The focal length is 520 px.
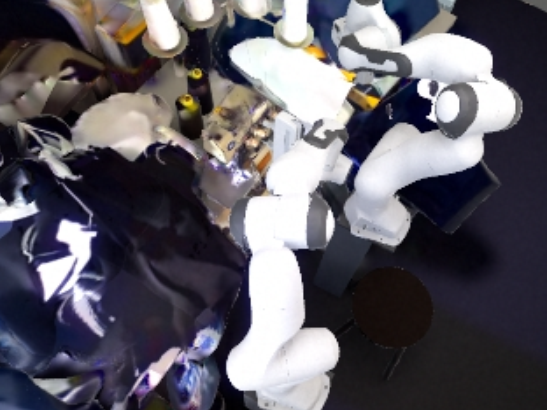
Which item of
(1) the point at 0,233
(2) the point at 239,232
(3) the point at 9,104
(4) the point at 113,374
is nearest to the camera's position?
(2) the point at 239,232

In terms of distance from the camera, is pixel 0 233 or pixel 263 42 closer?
pixel 0 233

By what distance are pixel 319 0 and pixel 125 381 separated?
1.422 metres

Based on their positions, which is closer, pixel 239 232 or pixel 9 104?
pixel 239 232

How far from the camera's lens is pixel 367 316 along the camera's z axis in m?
1.879

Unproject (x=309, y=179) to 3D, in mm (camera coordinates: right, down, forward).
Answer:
(81, -55, 1121)

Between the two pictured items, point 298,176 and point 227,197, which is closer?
point 298,176

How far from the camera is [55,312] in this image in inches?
54.76

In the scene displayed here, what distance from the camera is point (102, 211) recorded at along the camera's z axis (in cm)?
142.0

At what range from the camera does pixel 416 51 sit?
3.989ft

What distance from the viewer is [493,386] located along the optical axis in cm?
221.5

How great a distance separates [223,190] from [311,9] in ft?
2.558

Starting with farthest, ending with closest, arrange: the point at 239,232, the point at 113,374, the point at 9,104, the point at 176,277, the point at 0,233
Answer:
the point at 9,104 → the point at 176,277 → the point at 113,374 → the point at 0,233 → the point at 239,232

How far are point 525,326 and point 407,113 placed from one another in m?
1.193

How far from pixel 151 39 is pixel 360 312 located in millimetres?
1145

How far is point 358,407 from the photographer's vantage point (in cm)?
216.5

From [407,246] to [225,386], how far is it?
1.053 meters

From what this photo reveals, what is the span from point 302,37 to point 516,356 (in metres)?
1.688

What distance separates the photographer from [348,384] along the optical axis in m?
2.203

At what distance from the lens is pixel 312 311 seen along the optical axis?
2332mm

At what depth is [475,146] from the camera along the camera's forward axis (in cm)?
115.4

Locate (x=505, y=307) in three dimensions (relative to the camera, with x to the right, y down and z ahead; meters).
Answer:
(1.096, 0.480, 2.367)

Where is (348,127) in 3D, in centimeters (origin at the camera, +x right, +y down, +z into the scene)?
(28.2, -28.9, 193.2)
